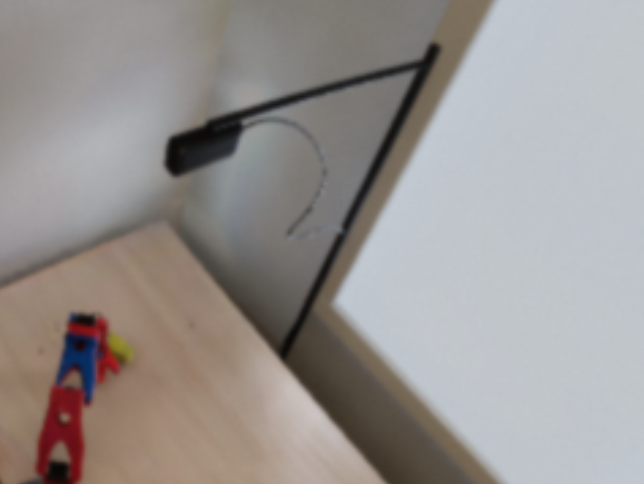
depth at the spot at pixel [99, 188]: 1.25 metres
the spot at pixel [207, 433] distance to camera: 1.09 metres
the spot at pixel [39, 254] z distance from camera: 1.24 metres
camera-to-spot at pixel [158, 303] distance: 1.24 metres
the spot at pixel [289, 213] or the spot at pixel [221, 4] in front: The spot at pixel [221, 4]
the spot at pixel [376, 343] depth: 1.25 metres
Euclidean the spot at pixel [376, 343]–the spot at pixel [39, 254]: 0.74 metres
